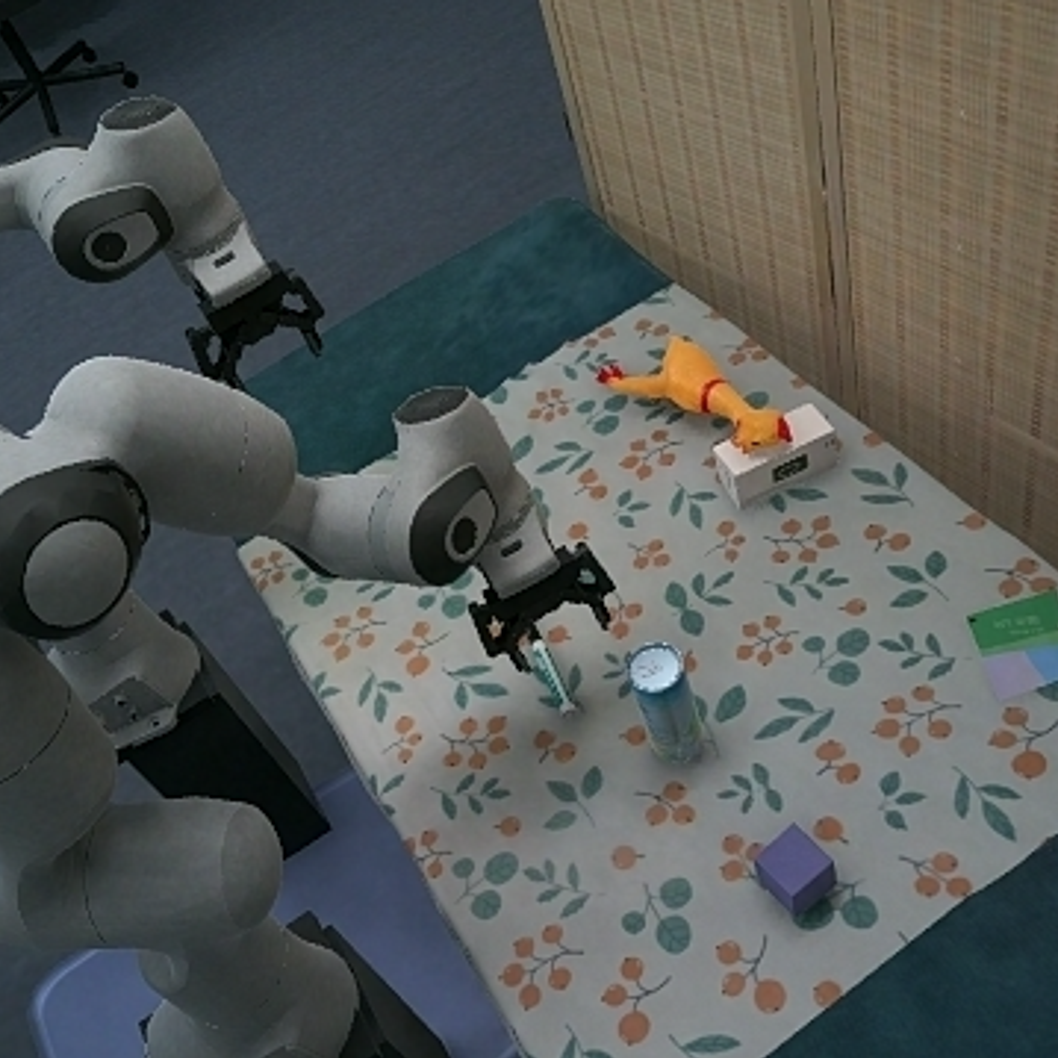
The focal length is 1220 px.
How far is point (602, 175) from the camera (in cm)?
188.9
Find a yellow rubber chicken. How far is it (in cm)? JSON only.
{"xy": [676, 378], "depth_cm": 152.9}
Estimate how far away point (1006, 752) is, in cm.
117.9
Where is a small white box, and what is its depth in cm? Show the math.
Location: (817, 443)
Endpoints: (722, 481), (833, 429)
Size in the image = √((833 - 722)² + (481 - 429)²) = 123 px
Actual size ≈ 13.8 cm
Distance = focal length × actual size / size in the image = 1220 × 13.8 / 123 = 136.9 cm
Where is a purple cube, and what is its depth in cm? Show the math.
Location: (806, 862)
Endpoints: (769, 844), (822, 897)
Size in the image = √((822 - 769)² + (897 - 844)²) = 75 px
Actual size ≈ 6.8 cm
Distance = focal length × actual size / size in the image = 1220 × 6.8 / 75 = 110.6 cm
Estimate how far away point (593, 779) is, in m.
1.288
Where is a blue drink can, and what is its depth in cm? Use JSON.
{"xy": [664, 708], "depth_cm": 118.7}
